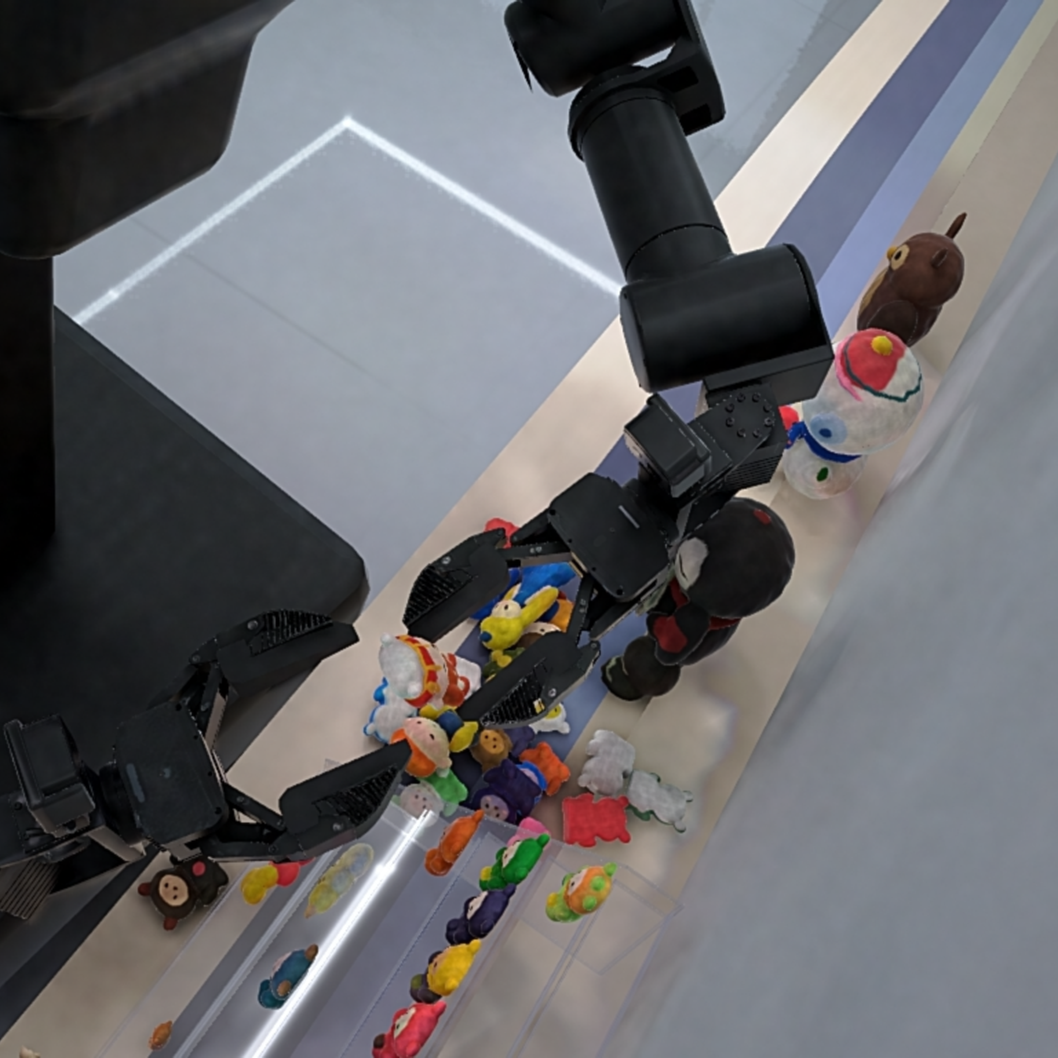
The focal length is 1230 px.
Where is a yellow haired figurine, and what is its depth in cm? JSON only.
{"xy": [550, 577], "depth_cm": 104.4}
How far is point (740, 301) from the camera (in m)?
0.80
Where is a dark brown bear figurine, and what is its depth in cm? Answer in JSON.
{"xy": [199, 875], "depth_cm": 85.4}
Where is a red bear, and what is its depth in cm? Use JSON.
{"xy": [415, 1027], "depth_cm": 71.3}
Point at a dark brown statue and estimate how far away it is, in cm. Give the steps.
Pixel: (938, 269)
Opposite edges: (888, 260), (954, 295)
Span in pixels = √((954 - 888)² + (295 - 260)²) = 75 px
Real span ≈ 7.7 cm
Distance from the camera = focal length · real span / span in pixels = 1230 · 7.7 / 75 = 126.3 cm
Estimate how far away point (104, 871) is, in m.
0.76
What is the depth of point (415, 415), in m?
1.75
